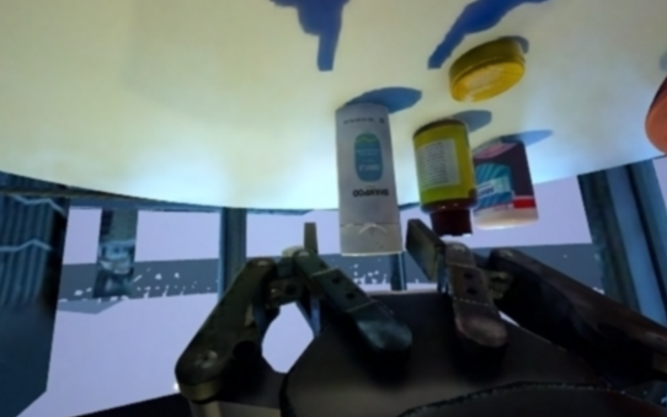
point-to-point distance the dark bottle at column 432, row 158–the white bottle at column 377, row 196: 8 centimeters.
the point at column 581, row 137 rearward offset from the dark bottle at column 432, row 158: 7 centimeters.
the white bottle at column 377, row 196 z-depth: 20 centimeters.
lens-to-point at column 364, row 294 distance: 9 centimeters.
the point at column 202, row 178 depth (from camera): 37 centimeters.
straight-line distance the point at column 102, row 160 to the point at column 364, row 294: 35 centimeters.
